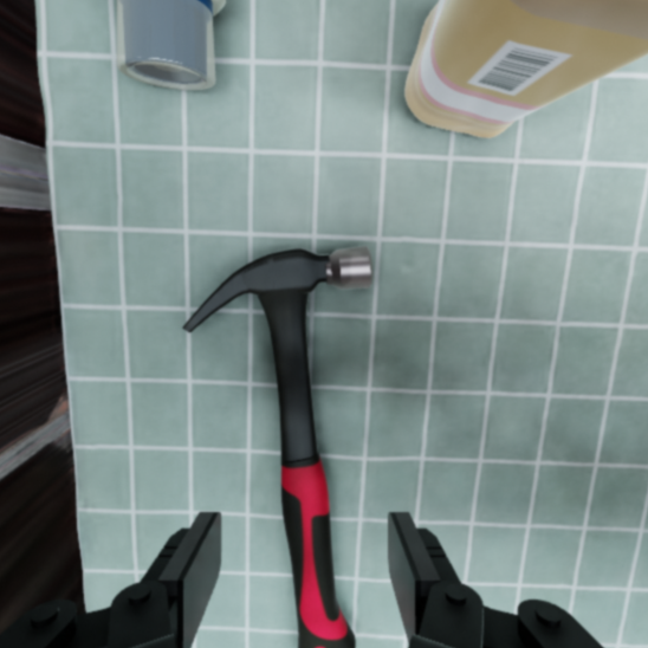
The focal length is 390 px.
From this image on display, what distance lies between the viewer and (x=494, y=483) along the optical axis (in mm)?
269

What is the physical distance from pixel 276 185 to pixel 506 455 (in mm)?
227

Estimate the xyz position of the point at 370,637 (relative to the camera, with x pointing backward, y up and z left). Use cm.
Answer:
(-29.7, -22.1, -3.3)

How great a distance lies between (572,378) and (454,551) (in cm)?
14.2

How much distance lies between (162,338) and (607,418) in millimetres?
288

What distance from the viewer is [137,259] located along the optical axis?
23.0 centimetres

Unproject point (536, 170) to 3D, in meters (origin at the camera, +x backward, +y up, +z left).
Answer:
(-0.221, 0.092, -0.122)

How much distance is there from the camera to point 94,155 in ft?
0.71

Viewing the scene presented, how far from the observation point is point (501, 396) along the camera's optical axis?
254mm

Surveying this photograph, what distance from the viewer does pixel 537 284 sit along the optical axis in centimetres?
23.7

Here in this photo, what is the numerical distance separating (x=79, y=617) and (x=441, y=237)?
0.725 feet

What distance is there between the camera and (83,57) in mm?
204

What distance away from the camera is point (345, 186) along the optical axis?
0.22 m

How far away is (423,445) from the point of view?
26.1cm

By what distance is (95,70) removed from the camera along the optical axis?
20.6 cm

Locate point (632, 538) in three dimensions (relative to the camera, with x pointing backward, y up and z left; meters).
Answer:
(-0.280, -0.142, -0.210)

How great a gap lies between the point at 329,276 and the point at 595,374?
0.596 feet
